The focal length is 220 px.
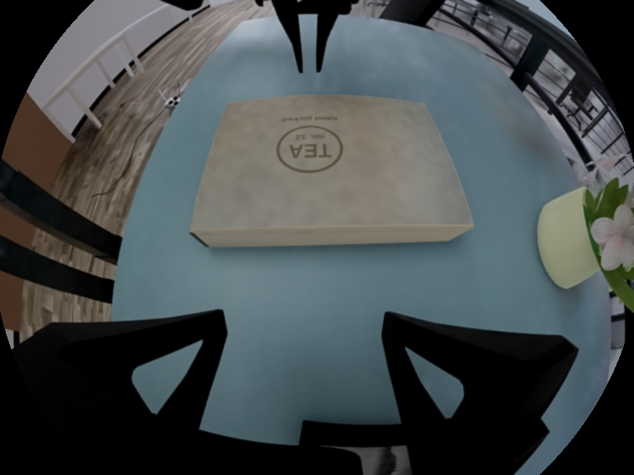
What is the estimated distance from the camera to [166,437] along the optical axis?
1.4 centimetres

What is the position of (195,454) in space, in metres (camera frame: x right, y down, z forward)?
(-0.013, 0.023, 0.013)

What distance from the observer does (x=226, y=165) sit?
168 millimetres

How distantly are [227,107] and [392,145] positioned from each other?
0.565 ft

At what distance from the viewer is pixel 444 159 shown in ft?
0.564

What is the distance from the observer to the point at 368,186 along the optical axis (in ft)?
0.524

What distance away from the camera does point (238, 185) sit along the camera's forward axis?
0.161 m

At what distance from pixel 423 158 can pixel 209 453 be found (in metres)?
0.209

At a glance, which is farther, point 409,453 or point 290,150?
point 290,150

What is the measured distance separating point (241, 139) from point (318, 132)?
6.8 centimetres

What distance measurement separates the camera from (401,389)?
65 millimetres

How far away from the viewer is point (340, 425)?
0.428ft

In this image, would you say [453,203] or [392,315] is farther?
[453,203]

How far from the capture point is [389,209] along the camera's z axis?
153 millimetres

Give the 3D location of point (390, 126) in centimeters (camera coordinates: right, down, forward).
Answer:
(6.8, -10.4, 18.4)

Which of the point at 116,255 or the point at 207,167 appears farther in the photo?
the point at 116,255
